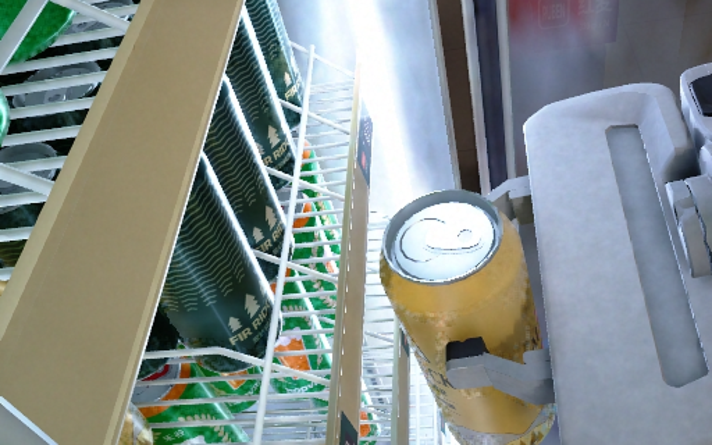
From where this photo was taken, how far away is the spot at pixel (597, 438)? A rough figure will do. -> 25 cm.
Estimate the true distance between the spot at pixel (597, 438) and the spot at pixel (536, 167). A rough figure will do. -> 14 cm.
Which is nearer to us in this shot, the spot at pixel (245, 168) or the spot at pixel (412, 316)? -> The spot at pixel (412, 316).
